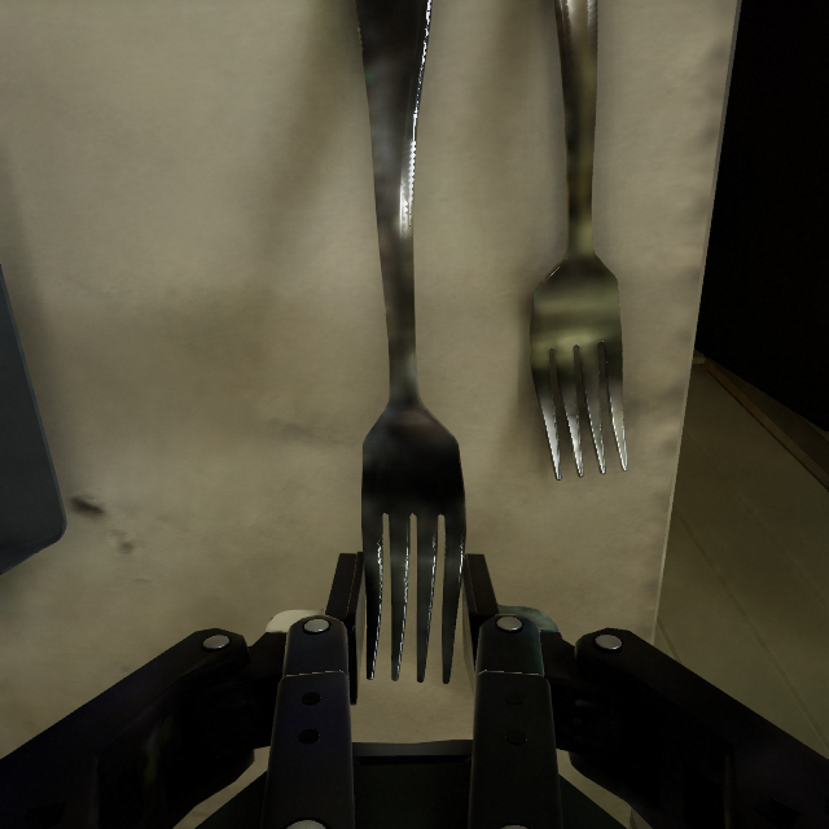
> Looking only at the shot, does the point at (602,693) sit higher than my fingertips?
No.
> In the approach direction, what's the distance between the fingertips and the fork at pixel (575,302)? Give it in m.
0.030 m more.
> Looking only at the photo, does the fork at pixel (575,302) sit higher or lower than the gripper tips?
In the photo, the fork at pixel (575,302) appears higher than the gripper tips.
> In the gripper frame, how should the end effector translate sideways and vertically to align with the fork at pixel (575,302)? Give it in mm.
Shift 46 mm right and 73 mm up.
